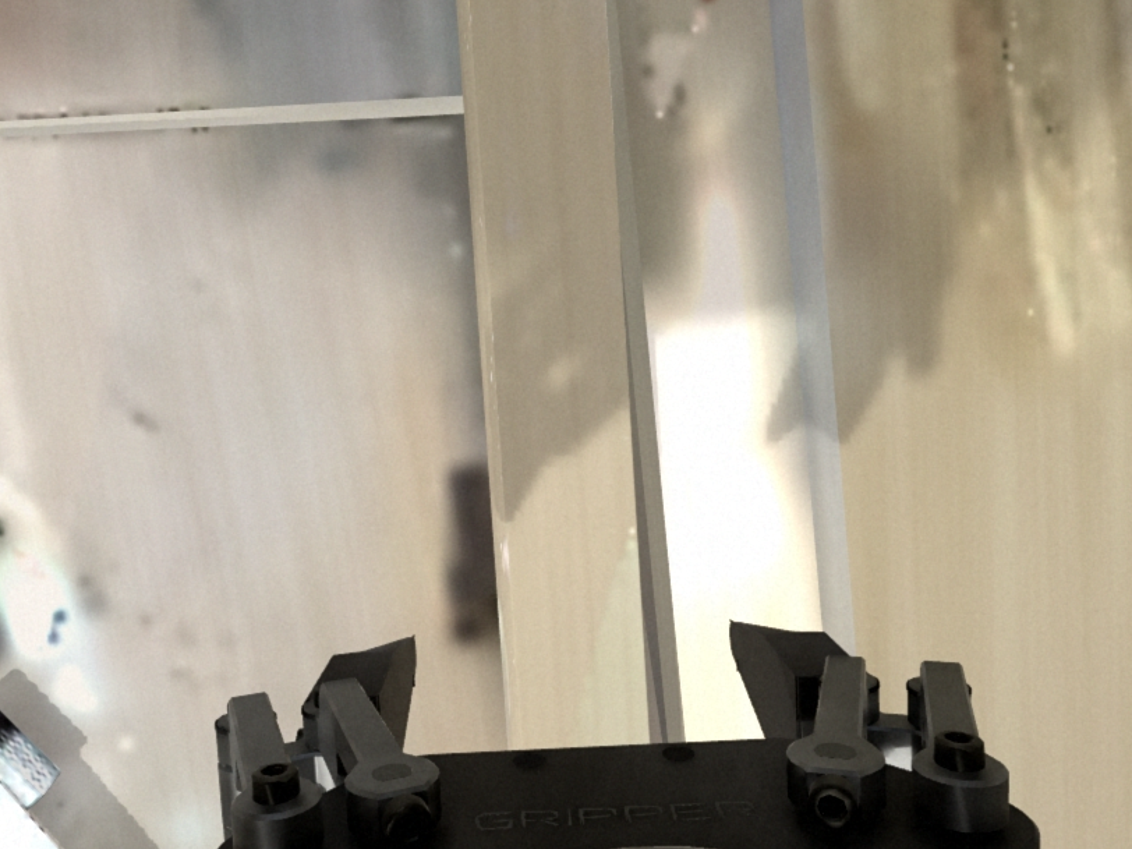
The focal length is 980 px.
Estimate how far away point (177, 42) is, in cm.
26.3
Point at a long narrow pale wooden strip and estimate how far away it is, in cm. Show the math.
Pixel: (536, 389)
Edge pixels: (477, 307), (622, 298)
Size in the image = √((622 − 477)² + (307 − 298)²) = 145 px
Physical size ≈ 4.1 cm
Distance = focal length × physical size / size in the image = 980 × 4.1 / 145 = 27.7 cm
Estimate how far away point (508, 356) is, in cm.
25.0
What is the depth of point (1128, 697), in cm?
29.6
